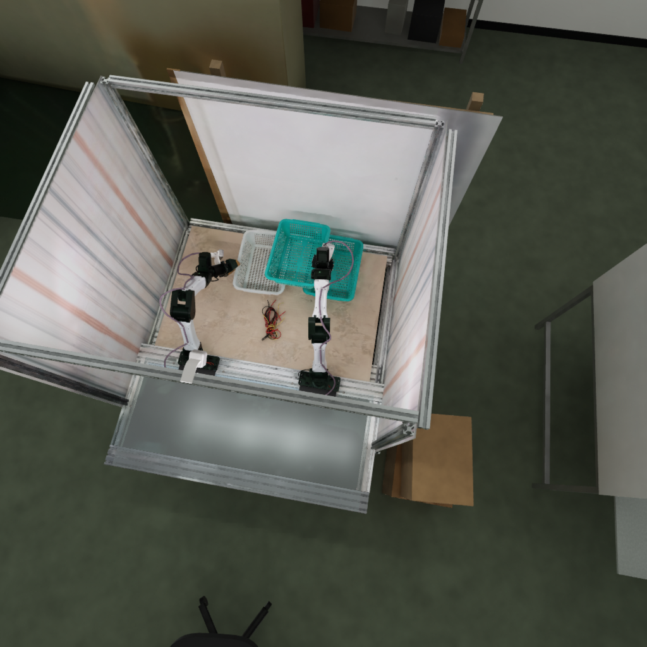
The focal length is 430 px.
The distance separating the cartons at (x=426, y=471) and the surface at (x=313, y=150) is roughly 1.52m.
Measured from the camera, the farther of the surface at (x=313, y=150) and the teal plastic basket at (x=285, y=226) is the teal plastic basket at (x=285, y=226).
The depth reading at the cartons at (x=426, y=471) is 2.01m.
